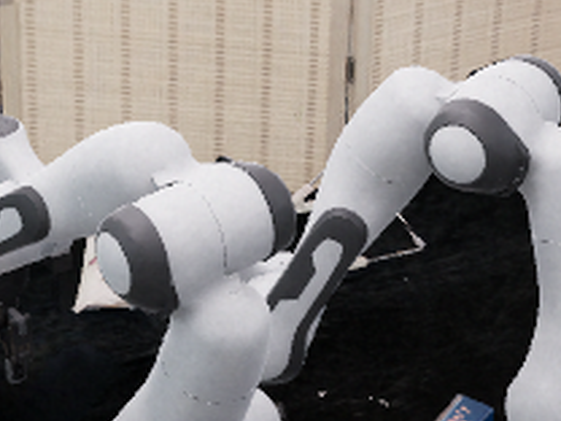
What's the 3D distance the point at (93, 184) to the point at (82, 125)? 1.44m
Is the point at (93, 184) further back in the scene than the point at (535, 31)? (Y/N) N
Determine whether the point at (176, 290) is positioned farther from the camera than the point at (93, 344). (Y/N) N
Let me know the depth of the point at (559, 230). 3.78m
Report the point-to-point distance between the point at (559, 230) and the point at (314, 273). 0.30m
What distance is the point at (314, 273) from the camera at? 3.91m
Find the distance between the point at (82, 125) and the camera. 5.04m
